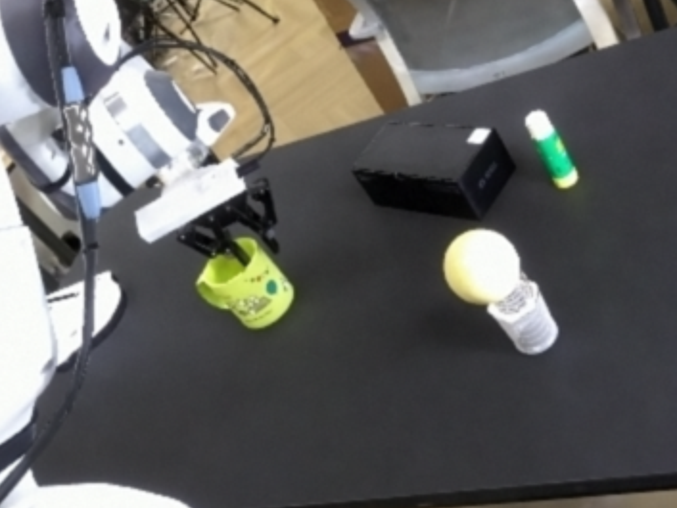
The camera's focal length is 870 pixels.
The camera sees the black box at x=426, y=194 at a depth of 45.4 inches.
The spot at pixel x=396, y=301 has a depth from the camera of 43.8 inches.
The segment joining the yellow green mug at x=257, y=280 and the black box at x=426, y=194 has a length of 9.9 inches.
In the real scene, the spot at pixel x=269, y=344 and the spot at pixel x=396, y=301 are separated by 7.5 inches, point to point.
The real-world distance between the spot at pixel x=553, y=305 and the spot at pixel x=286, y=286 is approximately 15.6 inches.
